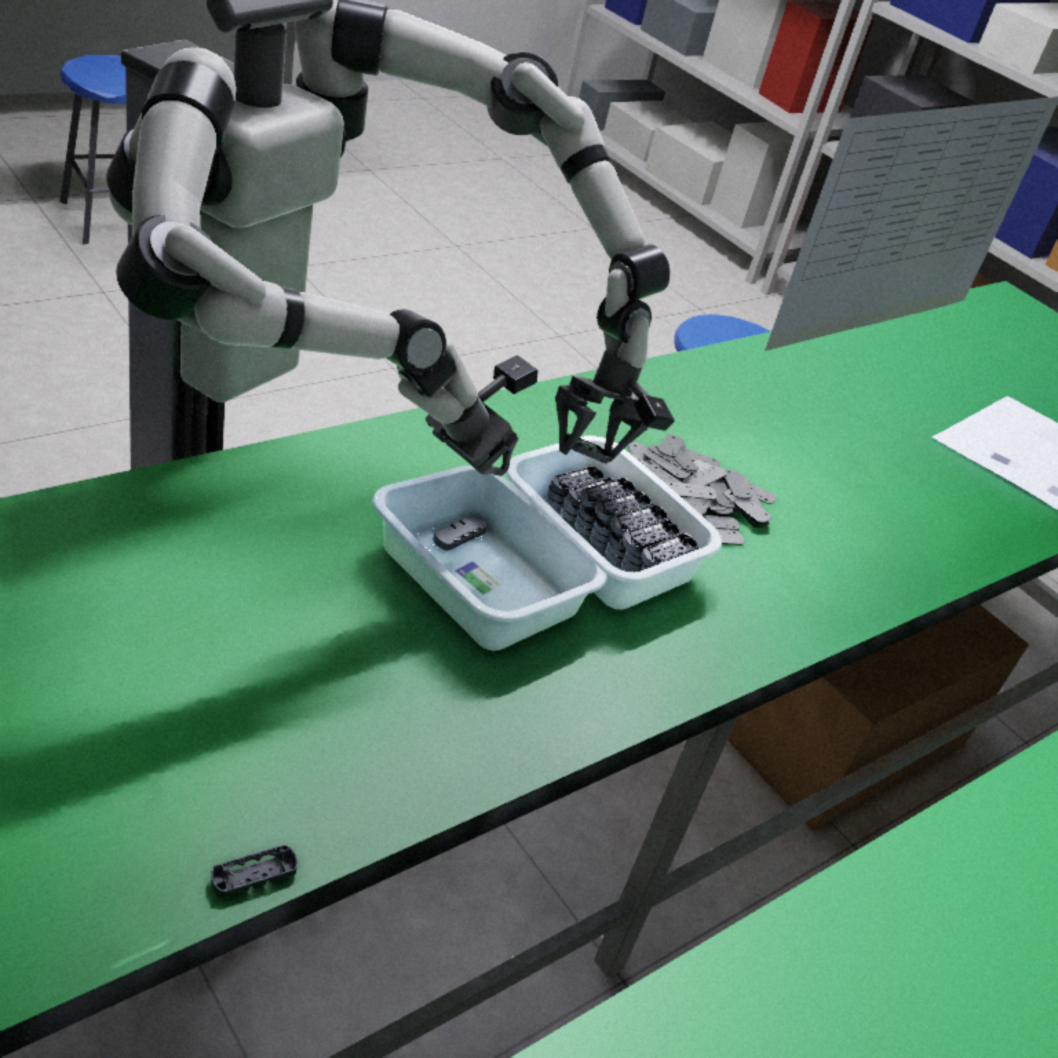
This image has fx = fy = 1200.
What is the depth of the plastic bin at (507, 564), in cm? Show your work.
Physical size ≈ 28.0 cm
Edges: (412, 479), (557, 623)
Apparent size = √((557 − 412)² + (623 − 479)²) = 204 px
Distance = focal length × physical size / apparent size = 1200 × 28.0 / 204 = 164.7 cm
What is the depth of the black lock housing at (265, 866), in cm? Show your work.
Physical size ≈ 8.8 cm
Edges: (210, 884), (297, 857)
Apparent size = √((297 − 210)² + (884 − 857)²) = 91 px
Distance = focal length × physical size / apparent size = 1200 × 8.8 / 91 = 116.0 cm
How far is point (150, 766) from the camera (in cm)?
127.2
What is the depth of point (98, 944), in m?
1.11
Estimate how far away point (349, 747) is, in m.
1.34
